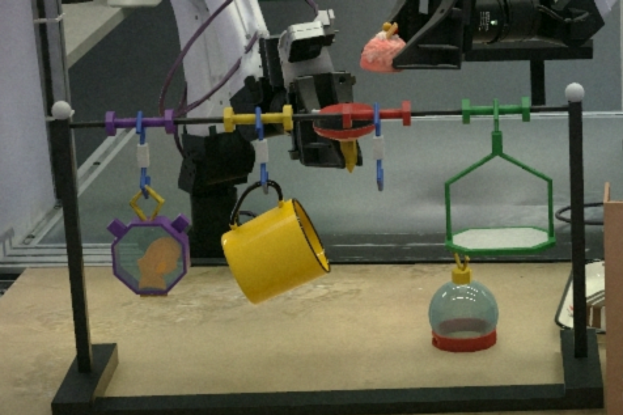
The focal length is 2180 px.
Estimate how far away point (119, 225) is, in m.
2.306
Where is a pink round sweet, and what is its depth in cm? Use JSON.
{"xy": [376, 54], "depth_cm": 238.6}
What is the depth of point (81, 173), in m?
3.248
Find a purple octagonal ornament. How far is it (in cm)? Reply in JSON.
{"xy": [143, 265], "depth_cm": 231.6}
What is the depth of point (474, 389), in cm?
229.0
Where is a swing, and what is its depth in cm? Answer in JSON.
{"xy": [500, 234], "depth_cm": 232.0}
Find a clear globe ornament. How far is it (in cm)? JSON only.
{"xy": [452, 313], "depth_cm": 243.2}
